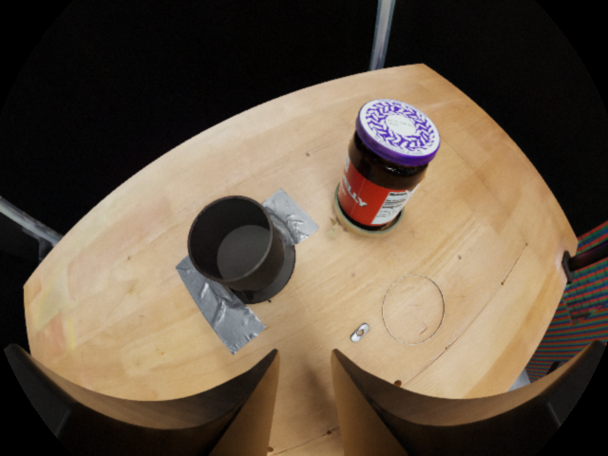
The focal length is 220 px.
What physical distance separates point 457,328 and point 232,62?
2.347 feet

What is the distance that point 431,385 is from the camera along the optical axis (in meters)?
0.178

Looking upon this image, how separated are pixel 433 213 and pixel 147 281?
1.244 feet

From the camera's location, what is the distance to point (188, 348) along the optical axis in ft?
0.665

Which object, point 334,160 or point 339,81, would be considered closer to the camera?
point 334,160

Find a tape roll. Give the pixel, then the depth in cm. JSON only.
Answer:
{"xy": [377, 235], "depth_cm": 23.0}

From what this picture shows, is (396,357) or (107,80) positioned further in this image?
(107,80)

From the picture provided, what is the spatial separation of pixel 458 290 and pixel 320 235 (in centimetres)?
18.3

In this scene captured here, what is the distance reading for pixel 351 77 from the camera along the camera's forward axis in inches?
14.74

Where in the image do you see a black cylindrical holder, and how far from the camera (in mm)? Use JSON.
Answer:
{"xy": [247, 238], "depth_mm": 247}

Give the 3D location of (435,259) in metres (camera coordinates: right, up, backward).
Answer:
(0.157, -0.038, -0.233)

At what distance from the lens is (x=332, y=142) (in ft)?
0.992

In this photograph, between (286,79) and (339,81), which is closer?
(339,81)

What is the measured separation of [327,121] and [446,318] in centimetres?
32.0

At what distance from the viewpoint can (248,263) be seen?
236mm

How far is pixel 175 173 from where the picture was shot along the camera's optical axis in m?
0.293

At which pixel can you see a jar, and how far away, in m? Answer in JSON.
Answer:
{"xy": [382, 180], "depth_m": 0.155}

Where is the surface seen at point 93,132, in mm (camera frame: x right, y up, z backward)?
(-533, 242, -349)

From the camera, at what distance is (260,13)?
35.9 cm

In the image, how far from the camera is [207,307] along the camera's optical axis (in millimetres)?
221
